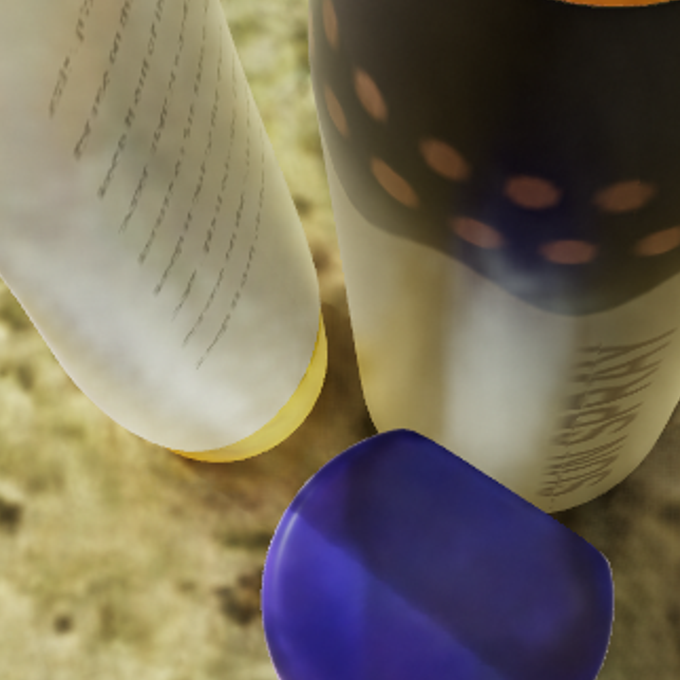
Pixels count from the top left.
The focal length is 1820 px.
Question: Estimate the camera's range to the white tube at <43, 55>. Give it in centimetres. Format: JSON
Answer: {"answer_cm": 16.2}

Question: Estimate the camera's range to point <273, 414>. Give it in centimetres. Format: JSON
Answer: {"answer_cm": 27.5}

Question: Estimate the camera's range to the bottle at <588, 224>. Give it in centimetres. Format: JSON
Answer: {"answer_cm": 16.2}

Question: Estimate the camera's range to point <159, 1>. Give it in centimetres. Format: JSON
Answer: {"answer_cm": 18.7}

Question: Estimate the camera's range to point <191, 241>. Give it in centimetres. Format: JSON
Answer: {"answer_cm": 21.3}

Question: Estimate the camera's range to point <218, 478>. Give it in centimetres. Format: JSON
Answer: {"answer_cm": 30.0}

